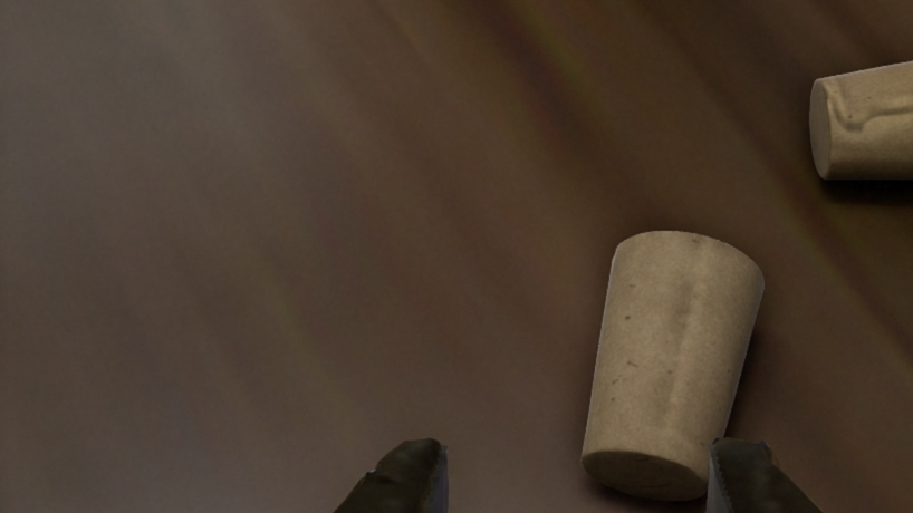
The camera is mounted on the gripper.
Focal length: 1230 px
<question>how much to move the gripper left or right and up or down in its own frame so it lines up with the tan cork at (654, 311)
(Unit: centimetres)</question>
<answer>It's 1.0 cm right and 1.0 cm down in the gripper's frame.</answer>
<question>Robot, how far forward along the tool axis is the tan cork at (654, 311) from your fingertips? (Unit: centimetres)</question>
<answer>Around 4.7 cm forward.</answer>
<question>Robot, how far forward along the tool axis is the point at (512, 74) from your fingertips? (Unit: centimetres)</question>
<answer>Around 10.5 cm forward.</answer>
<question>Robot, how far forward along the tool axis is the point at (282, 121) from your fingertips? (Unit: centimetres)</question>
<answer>Around 9.4 cm forward.</answer>
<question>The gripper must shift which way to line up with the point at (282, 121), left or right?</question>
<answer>My answer: left.</answer>
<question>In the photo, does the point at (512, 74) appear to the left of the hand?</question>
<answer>Yes</answer>
